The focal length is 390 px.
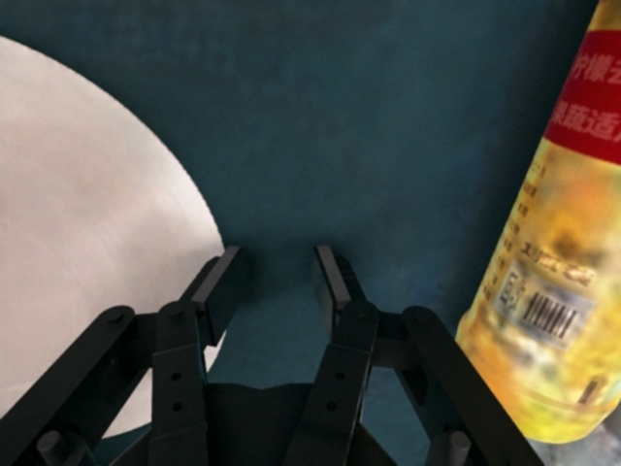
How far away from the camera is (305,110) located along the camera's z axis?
5.72 inches

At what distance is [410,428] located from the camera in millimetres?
226

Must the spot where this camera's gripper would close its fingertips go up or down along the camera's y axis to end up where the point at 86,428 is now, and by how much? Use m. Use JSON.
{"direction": "down", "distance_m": 0.041}

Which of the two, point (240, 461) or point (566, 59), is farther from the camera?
point (566, 59)

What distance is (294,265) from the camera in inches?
6.91

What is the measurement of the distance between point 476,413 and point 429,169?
3.57 inches

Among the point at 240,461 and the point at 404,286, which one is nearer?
the point at 240,461

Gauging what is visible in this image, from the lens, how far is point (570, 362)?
128 millimetres

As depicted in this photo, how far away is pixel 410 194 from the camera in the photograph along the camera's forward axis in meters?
0.161

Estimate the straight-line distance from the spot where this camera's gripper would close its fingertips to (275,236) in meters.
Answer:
0.013

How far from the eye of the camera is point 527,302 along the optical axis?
0.431 feet

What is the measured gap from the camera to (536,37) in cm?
13.5

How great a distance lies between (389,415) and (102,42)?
220 millimetres

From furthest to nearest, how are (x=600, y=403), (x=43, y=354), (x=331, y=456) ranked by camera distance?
(x=43, y=354), (x=600, y=403), (x=331, y=456)

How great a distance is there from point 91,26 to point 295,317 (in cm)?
14.0

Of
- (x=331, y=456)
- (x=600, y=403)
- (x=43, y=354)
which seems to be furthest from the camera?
(x=43, y=354)

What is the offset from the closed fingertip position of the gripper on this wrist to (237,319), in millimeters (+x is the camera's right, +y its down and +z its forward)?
(-22, 27, 20)

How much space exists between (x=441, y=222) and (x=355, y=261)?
0.132ft

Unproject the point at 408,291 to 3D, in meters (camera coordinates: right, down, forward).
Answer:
(0.045, 0.027, 0.183)

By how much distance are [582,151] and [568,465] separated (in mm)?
136

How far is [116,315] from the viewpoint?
126 millimetres

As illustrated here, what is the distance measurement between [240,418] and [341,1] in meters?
0.130

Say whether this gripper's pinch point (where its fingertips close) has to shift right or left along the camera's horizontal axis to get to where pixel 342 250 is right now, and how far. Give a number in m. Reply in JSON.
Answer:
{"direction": "right", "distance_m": 0.027}

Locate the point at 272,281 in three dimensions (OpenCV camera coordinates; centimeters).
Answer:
(-1.7, 2.2, 17.9)

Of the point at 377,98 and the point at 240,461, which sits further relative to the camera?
the point at 377,98

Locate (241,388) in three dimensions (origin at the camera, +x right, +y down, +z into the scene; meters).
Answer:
(-0.019, 0.043, 0.108)

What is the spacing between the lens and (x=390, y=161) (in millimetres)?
155
